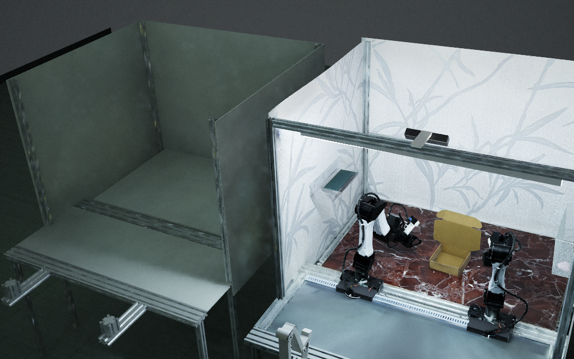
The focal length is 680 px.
Camera distance of the spot at pixel 554,321?
[A] 2.96 m [B] 1.52 m [C] 5.77 m
=> [A]
Camera distance of the white wire basket at 561,232?
[A] 6.50 m [B] 3.06 m
=> [B]
Camera distance of the spot at pixel 245,303?
[A] 1.94 m [B] 1.30 m [C] 2.89 m [D] 4.32 m
=> [D]
Camera distance of the clear plastic bin at 342,160?
[A] 6.63 m [B] 3.54 m [C] 1.01 m [D] 1.89 m
=> [B]
Camera distance of the brown cardboard box at 459,225?
[A] 3.29 m [B] 2.27 m
=> [A]
Camera distance of the spot at pixel 444,268?
[A] 6.39 m [B] 3.28 m
=> [B]
How far is the brown cardboard box at 459,225 to the white wire basket at 561,232?
[A] 0.46 m [B] 0.98 m [C] 0.22 m [D] 2.08 m
=> [A]
